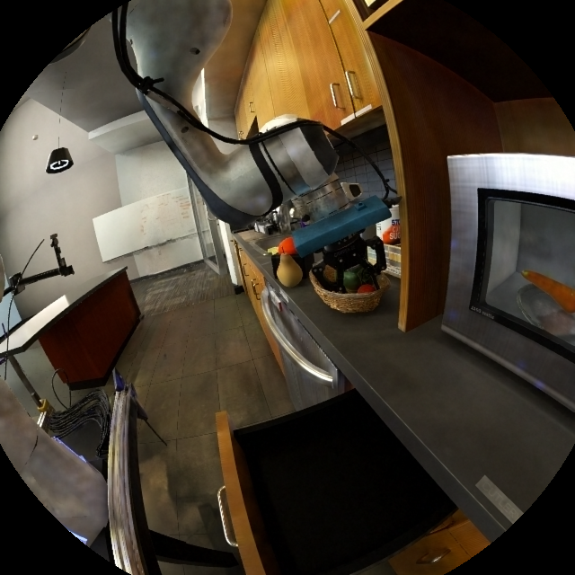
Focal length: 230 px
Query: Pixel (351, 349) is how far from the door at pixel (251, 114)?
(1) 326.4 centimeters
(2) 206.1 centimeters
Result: (2) 206.1 centimeters
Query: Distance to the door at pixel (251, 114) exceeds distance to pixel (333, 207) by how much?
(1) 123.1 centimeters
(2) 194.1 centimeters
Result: (1) 123.1 centimeters
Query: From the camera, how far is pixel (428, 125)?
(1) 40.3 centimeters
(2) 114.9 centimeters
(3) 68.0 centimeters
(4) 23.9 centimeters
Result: (4) 23.9 centimeters
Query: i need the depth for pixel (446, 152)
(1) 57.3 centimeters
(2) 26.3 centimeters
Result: (2) 26.3 centimeters
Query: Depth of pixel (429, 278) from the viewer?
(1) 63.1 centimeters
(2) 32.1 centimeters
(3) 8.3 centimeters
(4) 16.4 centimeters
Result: (2) 32.1 centimeters
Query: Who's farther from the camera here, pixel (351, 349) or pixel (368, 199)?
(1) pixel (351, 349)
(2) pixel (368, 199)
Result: (1) pixel (351, 349)
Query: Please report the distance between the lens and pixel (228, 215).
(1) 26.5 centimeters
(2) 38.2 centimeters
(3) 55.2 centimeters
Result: (1) 26.5 centimeters
